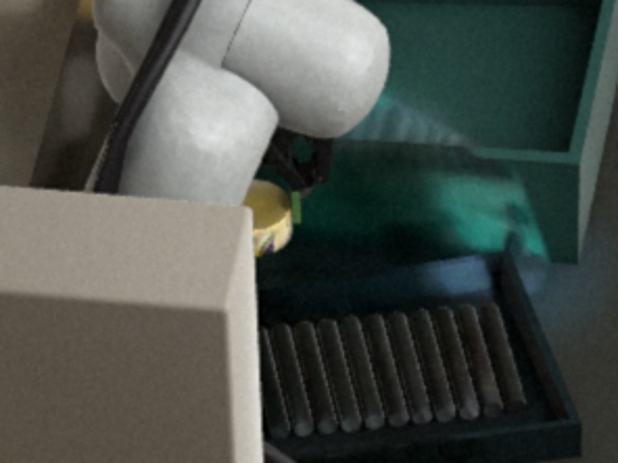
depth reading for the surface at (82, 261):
9.3 ft
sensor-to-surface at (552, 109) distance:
15.6 ft
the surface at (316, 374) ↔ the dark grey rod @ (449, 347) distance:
0.4 ft
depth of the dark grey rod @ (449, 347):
14.8 ft
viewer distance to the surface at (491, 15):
15.9 ft
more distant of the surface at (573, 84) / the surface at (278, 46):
the surface at (573, 84)
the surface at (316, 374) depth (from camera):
14.7 ft
